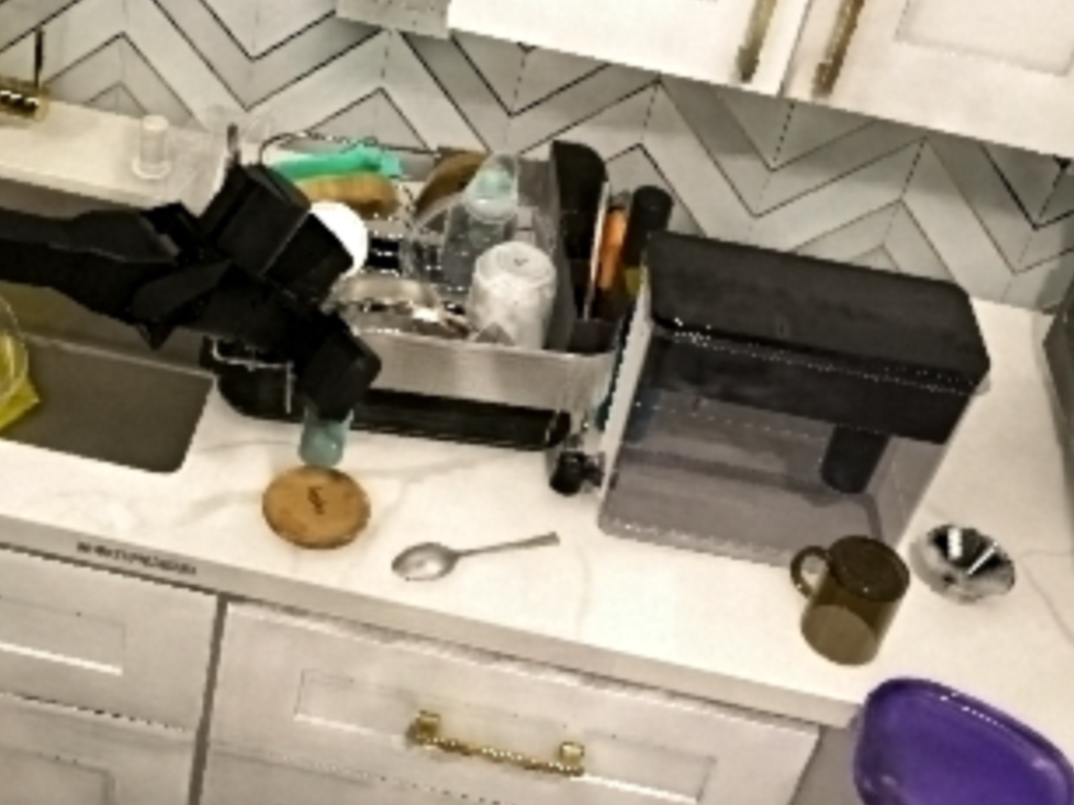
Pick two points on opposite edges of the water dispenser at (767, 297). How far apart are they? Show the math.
Actual size ≈ 28.8 cm
Edges: (647, 277), (982, 333)
Size in the image = √((982 − 647)² + (333 − 277)²) = 340 px
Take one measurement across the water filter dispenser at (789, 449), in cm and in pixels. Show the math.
Actual size ≈ 27.8 cm
Edges: (615, 390), (924, 496)
Size in the image = √((924 − 615)² + (496 − 390)²) = 327 px
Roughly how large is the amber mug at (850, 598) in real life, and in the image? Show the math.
Actual size ≈ 10.7 cm
Edges: (850, 536), (850, 664)
Size in the image = 664 − 536 = 128 px
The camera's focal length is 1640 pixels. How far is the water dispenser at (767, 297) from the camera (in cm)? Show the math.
Depth = focal length × actual size ÷ size in the image = 1640 × 28.8 ÷ 340 = 138.9 cm
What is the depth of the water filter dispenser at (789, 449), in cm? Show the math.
Depth = focal length × actual size ÷ size in the image = 1640 × 27.8 ÷ 327 = 139.4 cm
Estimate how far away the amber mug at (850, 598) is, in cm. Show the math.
Depth = focal length × actual size ÷ size in the image = 1640 × 10.7 ÷ 128 = 137.1 cm
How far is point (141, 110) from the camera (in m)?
1.908
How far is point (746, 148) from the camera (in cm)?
183.0
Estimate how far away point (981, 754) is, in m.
1.334
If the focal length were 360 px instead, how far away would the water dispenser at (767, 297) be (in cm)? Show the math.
Depth = focal length × actual size ÷ size in the image = 360 × 28.8 ÷ 340 = 30.5 cm
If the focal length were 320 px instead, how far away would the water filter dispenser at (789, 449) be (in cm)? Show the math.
Depth = focal length × actual size ÷ size in the image = 320 × 27.8 ÷ 327 = 27.2 cm
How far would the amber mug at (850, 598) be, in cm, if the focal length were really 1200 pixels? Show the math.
Depth = focal length × actual size ÷ size in the image = 1200 × 10.7 ÷ 128 = 100.3 cm
